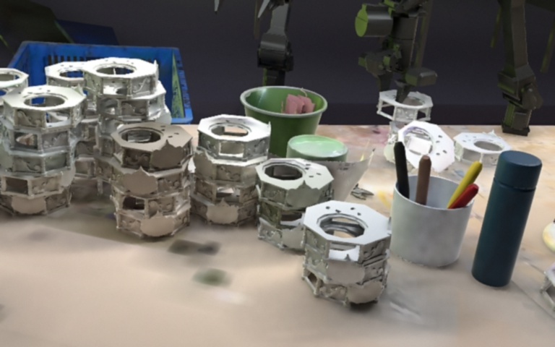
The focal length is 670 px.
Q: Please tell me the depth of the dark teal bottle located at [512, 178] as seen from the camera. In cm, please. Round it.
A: 92 cm.
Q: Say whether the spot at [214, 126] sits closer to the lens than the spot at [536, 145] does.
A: Yep.
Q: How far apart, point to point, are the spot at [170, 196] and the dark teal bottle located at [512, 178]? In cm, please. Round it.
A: 50 cm.
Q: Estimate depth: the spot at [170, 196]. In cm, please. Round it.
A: 102 cm.
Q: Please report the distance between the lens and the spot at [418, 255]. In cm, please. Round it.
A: 102 cm.
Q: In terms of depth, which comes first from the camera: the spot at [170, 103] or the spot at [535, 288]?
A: The spot at [535, 288].
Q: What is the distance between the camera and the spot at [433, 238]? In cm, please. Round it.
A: 101 cm.
